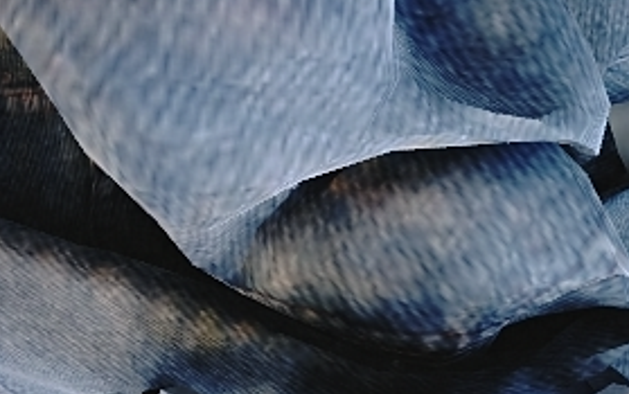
Under 0.083 meters from the camera, the spot at pixel (x=14, y=197)?
Answer: no
Under 0.08 meters from the camera, the spot at pixel (x=560, y=343)?
Answer: no
Under 0.2 meters from the camera, the spot at pixel (x=521, y=163)?
Answer: yes
Under 0.07 meters from the camera, the spot at pixel (x=463, y=197)?
Answer: no
Under 0.058 meters from the camera, the spot at pixel (x=433, y=100)?
Answer: no
Under 0.21 meters from the camera, the spot at pixel (x=325, y=39)?
Answer: yes
